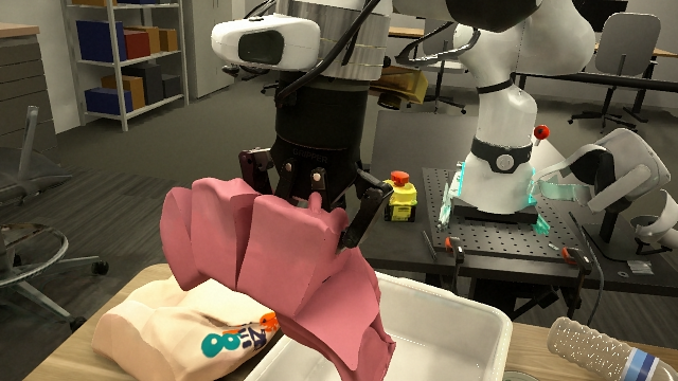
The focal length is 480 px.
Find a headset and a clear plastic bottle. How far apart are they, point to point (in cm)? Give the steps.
Headset: at (616, 189), depth: about 86.7 cm
Clear plastic bottle: at (564, 331), depth: about 73.4 cm
Difference in the image plane: about 26.7 cm
Depth difference = 86.7 - 73.4 = 13.3 cm
Distance = sqrt(difference in the image plane^2 + depth difference^2) = sqrt(26.7^2 + 13.3^2) = 29.8 cm
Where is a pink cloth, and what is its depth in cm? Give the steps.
Location: (227, 228)
Edge pixels: (166, 193), (380, 315)
Apparent size = sqrt((380 - 166)^2 + (315 - 193)^2) = 246 px
Real size: about 22.5 cm
Distance = focal length * real size / apparent size = 480 * 22.5 / 246 = 43.9 cm
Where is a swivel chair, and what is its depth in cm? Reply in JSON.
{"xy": [10, 273], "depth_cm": 179.0}
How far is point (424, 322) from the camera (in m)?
0.750
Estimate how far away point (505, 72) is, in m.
0.913
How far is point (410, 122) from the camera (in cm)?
184.6
